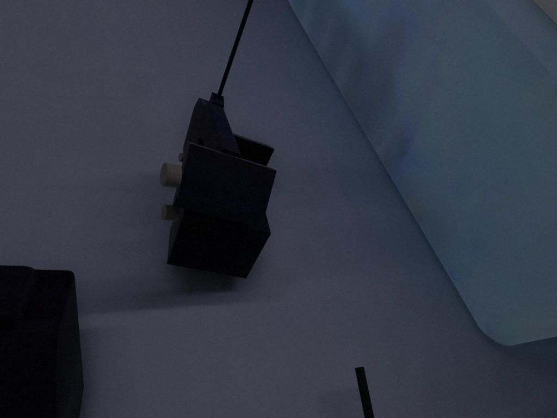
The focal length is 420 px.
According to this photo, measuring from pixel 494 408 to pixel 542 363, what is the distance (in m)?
0.050

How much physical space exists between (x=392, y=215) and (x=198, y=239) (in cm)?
14.3

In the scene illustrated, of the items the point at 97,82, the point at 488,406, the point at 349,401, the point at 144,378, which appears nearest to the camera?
the point at 144,378

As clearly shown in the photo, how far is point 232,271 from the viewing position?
192 millimetres

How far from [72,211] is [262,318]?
105 mm

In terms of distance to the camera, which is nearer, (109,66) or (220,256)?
(220,256)

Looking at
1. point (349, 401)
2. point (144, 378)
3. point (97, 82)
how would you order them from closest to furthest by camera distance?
point (144, 378) → point (349, 401) → point (97, 82)

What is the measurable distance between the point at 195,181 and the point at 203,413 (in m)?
0.097

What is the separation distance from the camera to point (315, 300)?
21.6cm

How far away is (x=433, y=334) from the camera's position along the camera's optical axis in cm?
22.8

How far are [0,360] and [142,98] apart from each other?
17.7 cm

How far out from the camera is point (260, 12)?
34.7 cm

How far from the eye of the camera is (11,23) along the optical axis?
254mm

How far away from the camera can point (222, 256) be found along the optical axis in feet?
0.599

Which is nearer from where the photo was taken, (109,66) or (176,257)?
(176,257)

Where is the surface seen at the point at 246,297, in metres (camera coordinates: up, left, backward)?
(-0.043, 0.016, -0.205)

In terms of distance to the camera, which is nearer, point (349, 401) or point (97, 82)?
point (349, 401)

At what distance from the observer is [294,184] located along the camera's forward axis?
0.255 metres

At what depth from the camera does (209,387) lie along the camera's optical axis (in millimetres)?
178

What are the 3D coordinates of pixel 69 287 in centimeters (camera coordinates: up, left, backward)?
(-2.6, 7.0, -14.0)

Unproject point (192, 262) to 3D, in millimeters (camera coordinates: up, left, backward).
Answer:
(-23, 37, -180)

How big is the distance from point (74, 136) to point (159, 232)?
0.236 ft

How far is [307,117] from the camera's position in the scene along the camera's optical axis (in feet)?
0.962
